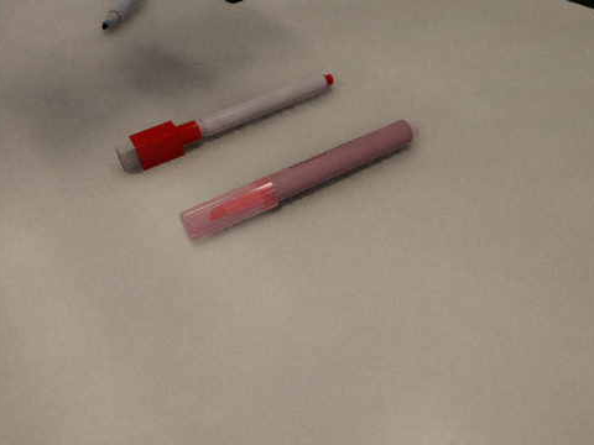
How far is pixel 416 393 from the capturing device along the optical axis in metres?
0.173

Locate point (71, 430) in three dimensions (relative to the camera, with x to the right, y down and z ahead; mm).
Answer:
(-72, 66, 171)

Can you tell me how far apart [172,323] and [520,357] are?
117 mm

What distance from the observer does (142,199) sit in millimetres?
243

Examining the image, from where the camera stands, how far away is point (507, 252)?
0.685 feet

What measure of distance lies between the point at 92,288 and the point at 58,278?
16 millimetres

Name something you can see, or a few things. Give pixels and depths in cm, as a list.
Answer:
- clear pink pen cap [233,210]: 21.8 cm
- red pen cap [145,144]: 24.8 cm
- white pen [116,10]: 36.1 cm

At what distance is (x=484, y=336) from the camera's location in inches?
7.29

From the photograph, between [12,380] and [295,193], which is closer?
[12,380]

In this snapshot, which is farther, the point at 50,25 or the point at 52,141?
the point at 50,25

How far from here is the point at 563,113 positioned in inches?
10.36

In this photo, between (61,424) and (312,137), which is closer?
(61,424)

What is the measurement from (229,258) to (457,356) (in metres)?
0.090

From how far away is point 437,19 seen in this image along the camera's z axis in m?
0.334

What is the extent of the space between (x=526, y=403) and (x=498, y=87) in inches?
6.64

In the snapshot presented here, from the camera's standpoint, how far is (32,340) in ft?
0.640

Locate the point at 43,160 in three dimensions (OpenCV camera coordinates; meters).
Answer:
(-0.127, -0.031, 0.269)

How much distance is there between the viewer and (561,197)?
226 millimetres
